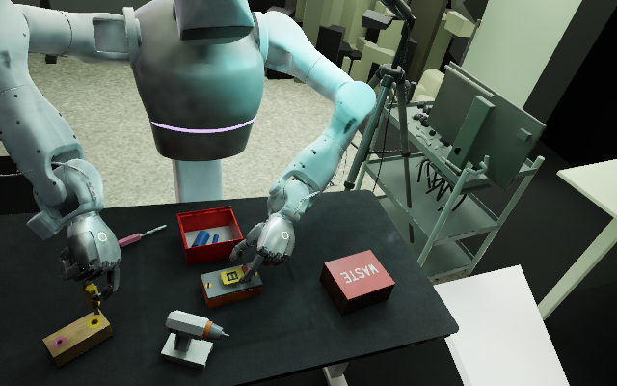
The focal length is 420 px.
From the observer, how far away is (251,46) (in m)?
1.095

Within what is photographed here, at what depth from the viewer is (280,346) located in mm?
990

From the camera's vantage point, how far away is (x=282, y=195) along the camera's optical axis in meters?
1.057

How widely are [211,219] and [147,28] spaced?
1.726 feet

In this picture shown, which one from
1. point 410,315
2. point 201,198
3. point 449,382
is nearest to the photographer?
point 410,315

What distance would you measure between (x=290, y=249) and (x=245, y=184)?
160.3cm

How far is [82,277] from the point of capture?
2.584ft

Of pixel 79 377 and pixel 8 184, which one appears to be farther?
pixel 8 184

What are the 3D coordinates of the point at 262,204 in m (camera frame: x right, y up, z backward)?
(-0.149, -0.036, -1.362)

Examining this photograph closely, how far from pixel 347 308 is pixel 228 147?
55.1 centimetres

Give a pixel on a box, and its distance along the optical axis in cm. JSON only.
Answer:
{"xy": [362, 302], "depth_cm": 108.6}

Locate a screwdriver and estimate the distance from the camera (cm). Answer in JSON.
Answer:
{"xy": [92, 289], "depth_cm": 83.7}

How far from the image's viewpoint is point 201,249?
43.03 inches

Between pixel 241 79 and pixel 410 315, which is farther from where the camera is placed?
pixel 410 315

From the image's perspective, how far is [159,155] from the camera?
2658mm

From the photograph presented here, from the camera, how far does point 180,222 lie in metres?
1.146

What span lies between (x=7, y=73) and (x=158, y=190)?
1.715 meters

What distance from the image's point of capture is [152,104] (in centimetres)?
104.1

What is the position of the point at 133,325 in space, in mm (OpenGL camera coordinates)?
(-404, -306, -969)

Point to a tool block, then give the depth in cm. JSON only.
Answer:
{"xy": [78, 341], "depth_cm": 87.1}

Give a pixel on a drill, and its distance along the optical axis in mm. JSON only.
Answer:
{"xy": [181, 350], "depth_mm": 911}
